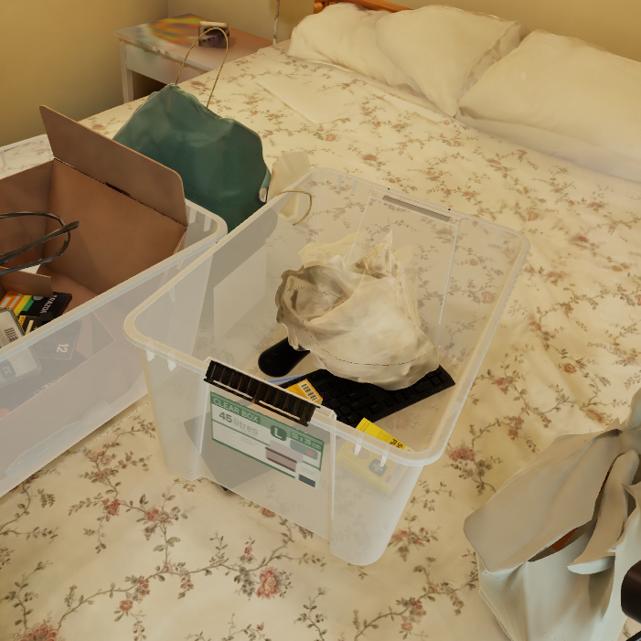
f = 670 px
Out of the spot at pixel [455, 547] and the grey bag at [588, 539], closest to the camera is the grey bag at [588, 539].
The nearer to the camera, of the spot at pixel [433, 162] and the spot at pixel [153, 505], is the spot at pixel [153, 505].
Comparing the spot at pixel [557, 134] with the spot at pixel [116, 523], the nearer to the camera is the spot at pixel [116, 523].
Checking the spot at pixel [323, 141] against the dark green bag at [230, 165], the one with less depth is the dark green bag at [230, 165].
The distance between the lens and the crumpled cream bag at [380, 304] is 969mm.
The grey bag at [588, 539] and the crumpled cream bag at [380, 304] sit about 411mm from each other.
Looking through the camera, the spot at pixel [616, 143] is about 1678mm away.
